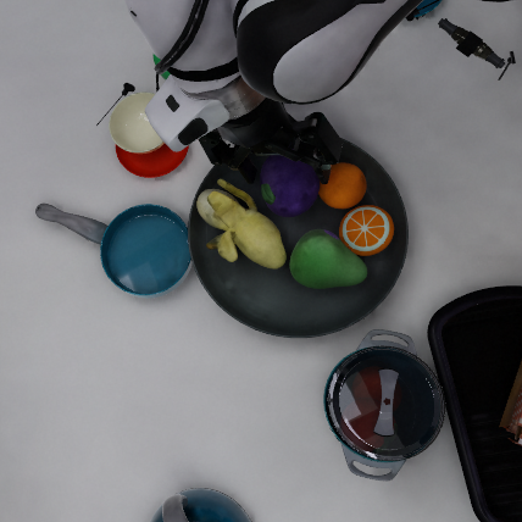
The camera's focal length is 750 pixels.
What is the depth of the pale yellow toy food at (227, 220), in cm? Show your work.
Real size ≈ 11.7 cm
Endpoints: (202, 191), (268, 268)
Size in the image = sqrt((268 - 202)^2 + (268 - 191)^2) = 101 px
Distance = focal length * real size / size in the image = 750 * 11.7 / 101 = 86.9 cm
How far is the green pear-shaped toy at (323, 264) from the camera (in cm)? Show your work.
Real size ≈ 7.3 cm
Endpoints: (298, 241), (346, 286)
Size in the image = sqrt((346 - 298)^2 + (286 - 241)^2) = 66 px
Distance = focal length * real size / size in the image = 750 * 7.3 / 66 = 83.0 cm
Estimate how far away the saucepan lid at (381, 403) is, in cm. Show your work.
Real size ≈ 11.2 cm
Endpoints: (328, 403), (445, 403)
Size in the image = 445 - 328 = 117 px
Distance = focal length * real size / size in the image = 750 * 11.2 / 117 = 71.8 cm
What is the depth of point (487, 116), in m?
0.903
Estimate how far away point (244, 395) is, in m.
0.861
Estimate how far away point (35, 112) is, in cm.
101.0
